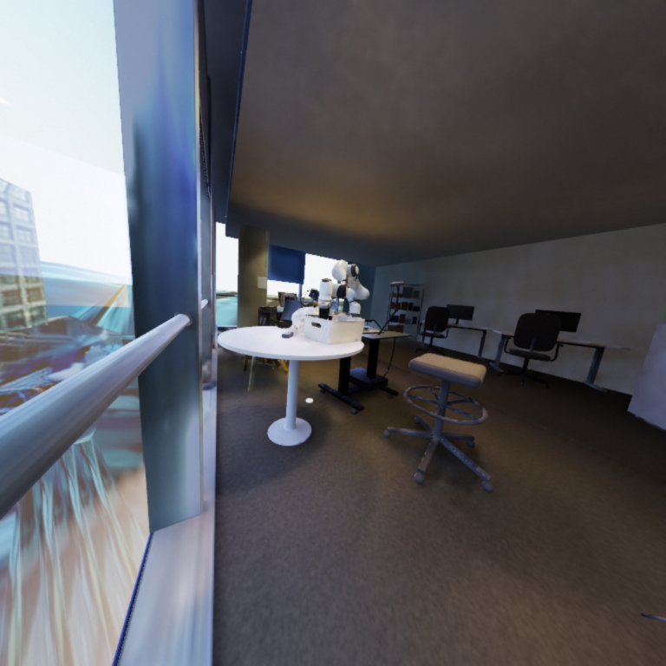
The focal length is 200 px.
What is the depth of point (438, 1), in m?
1.01
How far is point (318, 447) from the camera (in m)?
1.40
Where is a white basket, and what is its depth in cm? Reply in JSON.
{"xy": [339, 329], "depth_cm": 130.6}
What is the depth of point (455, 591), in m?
0.74
